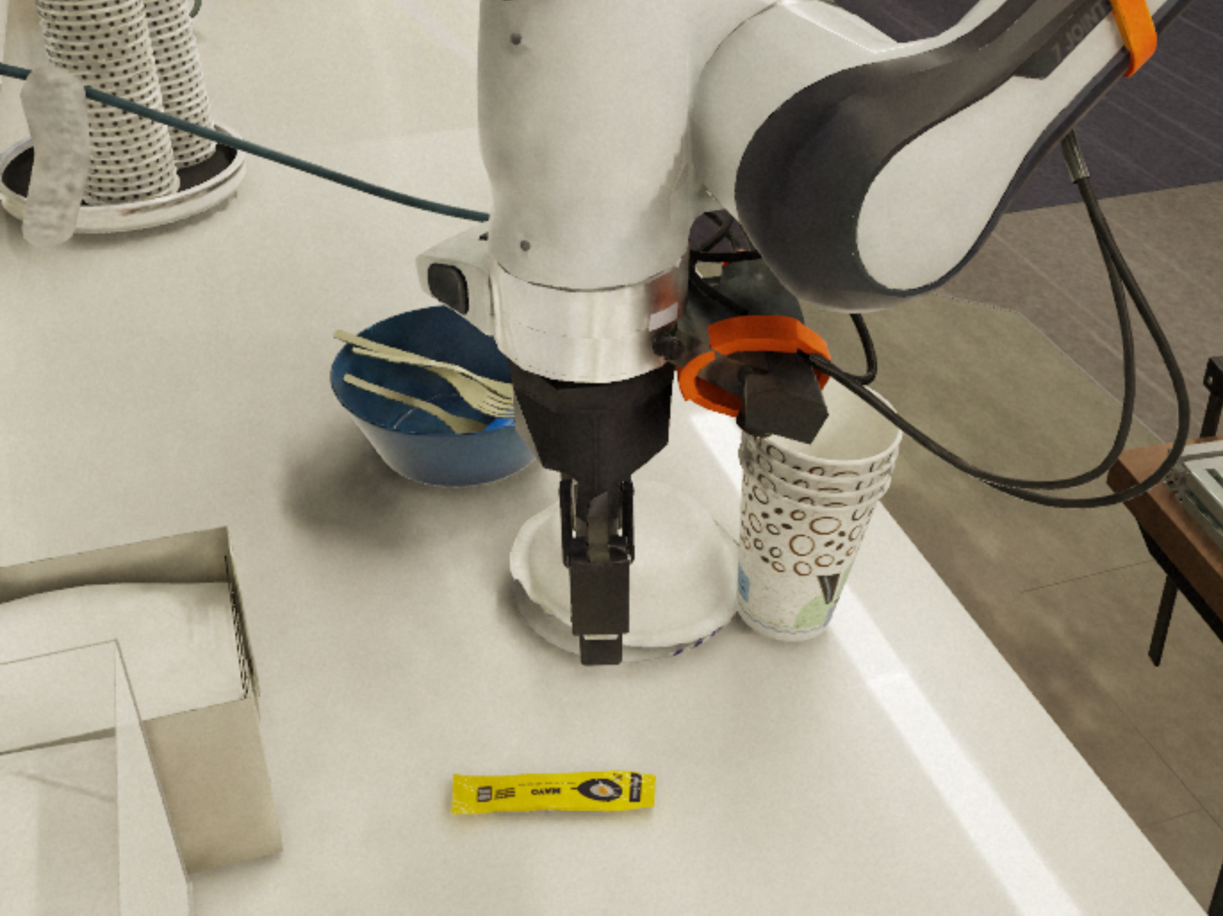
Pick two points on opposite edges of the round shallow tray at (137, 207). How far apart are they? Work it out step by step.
Actual span ≈ 16.5 cm
Edges: (78, 232), (244, 163)
Span in pixels = √((244 - 78)² + (232 - 163)²) = 180 px
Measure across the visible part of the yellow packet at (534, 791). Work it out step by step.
Actual span ≈ 10.7 cm
Edges: (453, 794), (656, 789)
Span in pixels = √((656 - 453)² + (794 - 789)²) = 203 px
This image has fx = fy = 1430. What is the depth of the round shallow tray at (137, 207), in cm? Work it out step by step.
Distance = focal length × actual span / span in pixels = 1430 × 16.5 / 180 = 131.1 cm
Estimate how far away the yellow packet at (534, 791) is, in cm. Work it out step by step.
Distance = focal length × actual span / span in pixels = 1430 × 10.7 / 203 = 75.4 cm
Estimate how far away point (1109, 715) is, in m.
2.010
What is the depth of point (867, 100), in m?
0.509
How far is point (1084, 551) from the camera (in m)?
2.318
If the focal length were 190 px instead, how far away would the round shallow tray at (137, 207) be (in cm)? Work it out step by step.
Distance = focal length × actual span / span in pixels = 190 × 16.5 / 180 = 17.4 cm
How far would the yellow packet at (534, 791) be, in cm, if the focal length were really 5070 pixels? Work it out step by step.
Distance = focal length × actual span / span in pixels = 5070 × 10.7 / 203 = 267.2 cm
